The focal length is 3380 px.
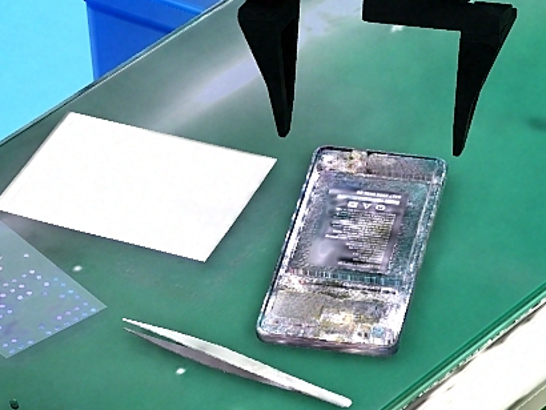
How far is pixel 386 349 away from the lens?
1.72 meters

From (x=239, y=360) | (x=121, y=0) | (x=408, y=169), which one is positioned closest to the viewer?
(x=239, y=360)

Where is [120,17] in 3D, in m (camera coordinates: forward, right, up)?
(2.702, -0.122, 0.150)

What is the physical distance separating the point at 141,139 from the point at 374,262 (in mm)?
176

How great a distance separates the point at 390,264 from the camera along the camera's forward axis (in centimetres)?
177.2

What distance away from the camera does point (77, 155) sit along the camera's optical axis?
73.41 inches

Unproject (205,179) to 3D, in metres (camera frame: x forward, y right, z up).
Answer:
(1.844, -0.037, 0.014)

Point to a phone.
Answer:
(330, 278)

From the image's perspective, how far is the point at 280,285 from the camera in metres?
1.76

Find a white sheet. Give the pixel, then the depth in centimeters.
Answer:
(211,191), 183.6 centimeters

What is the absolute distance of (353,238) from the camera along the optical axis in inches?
70.47

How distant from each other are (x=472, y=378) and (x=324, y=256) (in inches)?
4.70

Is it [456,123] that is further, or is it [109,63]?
[109,63]

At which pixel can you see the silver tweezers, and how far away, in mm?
(209, 353), 1715 mm

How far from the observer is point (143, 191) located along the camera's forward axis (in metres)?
1.84

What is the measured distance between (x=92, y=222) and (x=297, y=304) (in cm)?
13.5

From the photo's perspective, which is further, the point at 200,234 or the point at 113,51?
the point at 113,51

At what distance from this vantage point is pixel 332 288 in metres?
1.76

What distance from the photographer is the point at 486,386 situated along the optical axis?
1.70 meters

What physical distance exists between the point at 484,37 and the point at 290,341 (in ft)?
0.60
